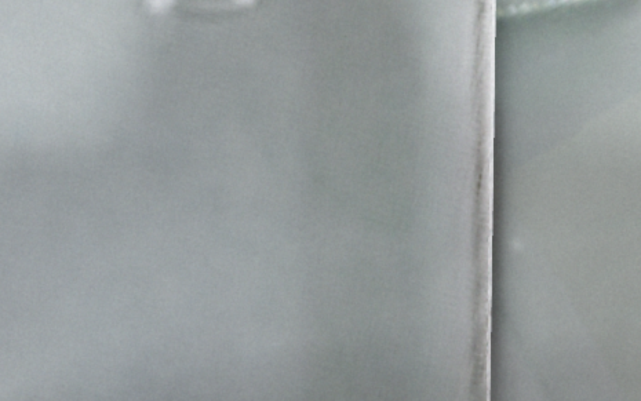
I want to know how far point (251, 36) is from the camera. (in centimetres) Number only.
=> 11.4
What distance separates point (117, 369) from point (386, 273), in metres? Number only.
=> 0.044
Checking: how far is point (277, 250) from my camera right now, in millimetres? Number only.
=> 116
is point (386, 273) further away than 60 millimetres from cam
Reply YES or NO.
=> YES.
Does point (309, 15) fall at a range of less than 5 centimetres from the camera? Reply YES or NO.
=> NO.
